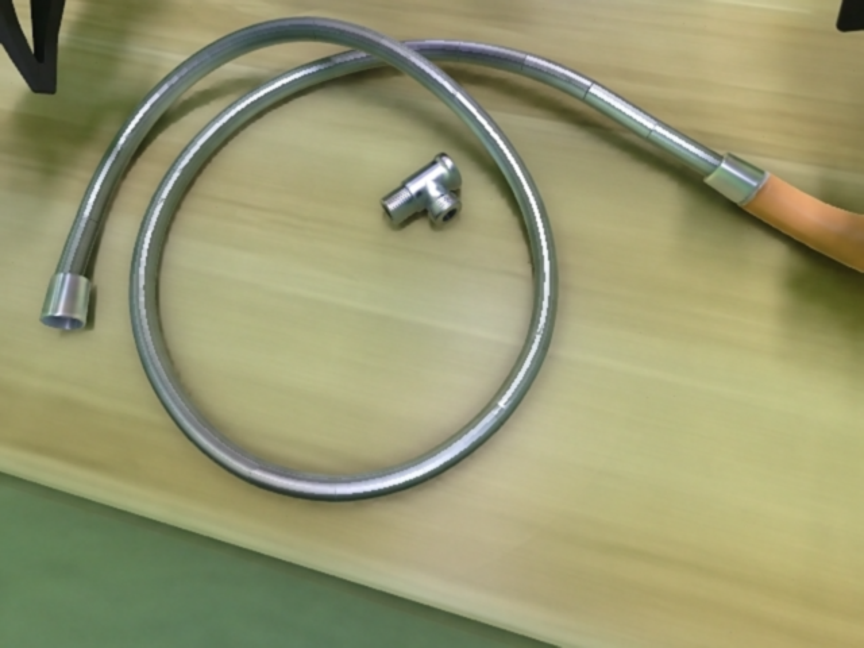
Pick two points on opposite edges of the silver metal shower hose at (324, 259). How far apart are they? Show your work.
Physical size ≈ 33.0 cm
Edges: (182, 432), (501, 46)
Size in the image = √((501 - 182)² + (432 - 46)²) = 501 px
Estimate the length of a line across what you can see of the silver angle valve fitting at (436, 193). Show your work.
Physical size ≈ 5.3 cm
Edges: (397, 224), (460, 175)
Size in the image = √((460 - 397)² + (224 - 175)²) = 80 px
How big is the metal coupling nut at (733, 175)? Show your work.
Physical size ≈ 2.5 cm
Edges: (718, 165), (753, 189)
Size in the image = √((753 - 718)² + (189 - 165)²) = 42 px
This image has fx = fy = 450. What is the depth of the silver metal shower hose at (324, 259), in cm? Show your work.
Depth = focal length · physical size / size in the image = 450 · 33.0 / 501 = 29.6 cm
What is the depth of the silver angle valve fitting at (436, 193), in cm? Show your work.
Depth = focal length · physical size / size in the image = 450 · 5.3 / 80 = 29.8 cm
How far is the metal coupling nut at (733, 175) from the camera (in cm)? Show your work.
Depth = focal length · physical size / size in the image = 450 · 2.5 / 42 = 26.8 cm
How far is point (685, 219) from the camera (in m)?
0.302
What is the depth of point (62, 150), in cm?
34.8
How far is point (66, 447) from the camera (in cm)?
27.9
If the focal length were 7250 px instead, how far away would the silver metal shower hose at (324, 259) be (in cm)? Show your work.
Depth = focal length · physical size / size in the image = 7250 · 33.0 / 501 = 477.5 cm
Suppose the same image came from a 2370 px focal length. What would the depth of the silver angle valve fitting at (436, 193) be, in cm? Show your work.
Depth = focal length · physical size / size in the image = 2370 · 5.3 / 80 = 157.0 cm
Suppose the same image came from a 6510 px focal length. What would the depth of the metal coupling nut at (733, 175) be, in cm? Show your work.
Depth = focal length · physical size / size in the image = 6510 · 2.5 / 42 = 387.5 cm
